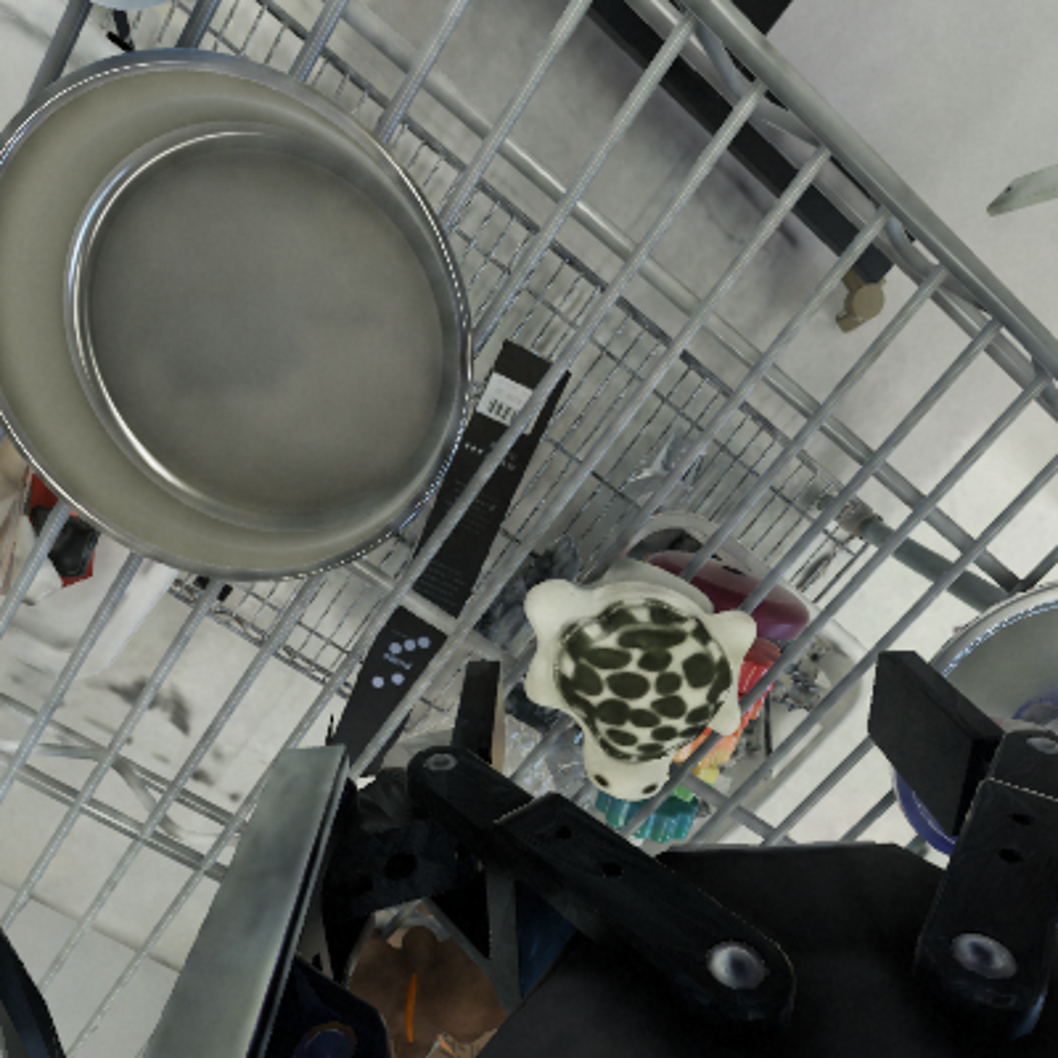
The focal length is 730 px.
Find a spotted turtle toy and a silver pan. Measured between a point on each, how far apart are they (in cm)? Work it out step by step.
Spotted turtle toy: at (644, 675), depth ≈ 17.7 cm
Silver pan: at (189, 207), depth ≈ 15.9 cm
Offset in the image plane ≈ 14.4 cm
Depth offset = 17.7 − 15.9 = 1.8 cm
Straight-line distance = √(offset in the image plane² + depth offset²) = √(14.4² + 1.8²) = 14.5 cm
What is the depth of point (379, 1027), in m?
0.073
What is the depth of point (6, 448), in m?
0.485
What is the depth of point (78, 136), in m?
0.138
